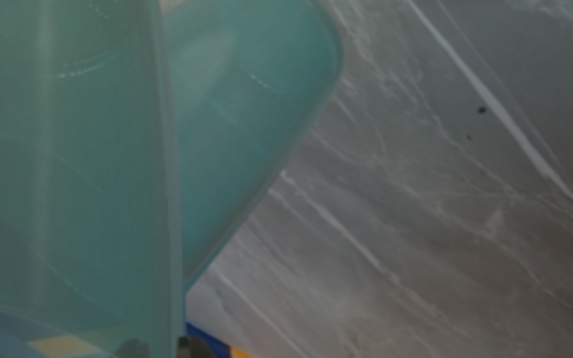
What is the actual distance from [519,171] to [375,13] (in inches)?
2.86

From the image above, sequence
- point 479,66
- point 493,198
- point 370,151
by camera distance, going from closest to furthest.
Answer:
1. point 479,66
2. point 493,198
3. point 370,151

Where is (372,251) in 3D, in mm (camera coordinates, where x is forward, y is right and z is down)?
(461, 36, 31)

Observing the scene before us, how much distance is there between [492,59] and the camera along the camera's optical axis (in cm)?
34.7

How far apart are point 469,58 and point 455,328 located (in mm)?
150

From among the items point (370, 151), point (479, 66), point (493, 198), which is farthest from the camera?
point (370, 151)

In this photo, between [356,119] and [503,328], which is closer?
[356,119]

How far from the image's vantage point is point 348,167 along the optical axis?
0.431 metres

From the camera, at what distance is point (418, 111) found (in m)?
0.384

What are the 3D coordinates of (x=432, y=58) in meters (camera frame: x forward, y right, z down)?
(0.362, 0.048, -0.040)

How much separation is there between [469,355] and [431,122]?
13.1 cm

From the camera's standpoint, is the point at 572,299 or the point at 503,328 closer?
the point at 572,299

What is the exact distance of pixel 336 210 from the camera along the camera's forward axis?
45.7 centimetres

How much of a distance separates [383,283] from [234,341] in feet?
0.572

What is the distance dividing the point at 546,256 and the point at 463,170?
0.043 m

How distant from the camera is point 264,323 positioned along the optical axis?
0.577m

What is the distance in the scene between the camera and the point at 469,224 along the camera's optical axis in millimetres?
408

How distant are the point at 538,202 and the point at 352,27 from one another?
3.43 inches

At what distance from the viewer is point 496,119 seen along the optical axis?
0.363 metres

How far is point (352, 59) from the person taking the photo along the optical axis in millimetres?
387

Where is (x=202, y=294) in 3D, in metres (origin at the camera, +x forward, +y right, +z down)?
(0.603, -0.047, 0.065)

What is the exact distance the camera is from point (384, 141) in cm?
40.6

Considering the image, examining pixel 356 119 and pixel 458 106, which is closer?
pixel 458 106
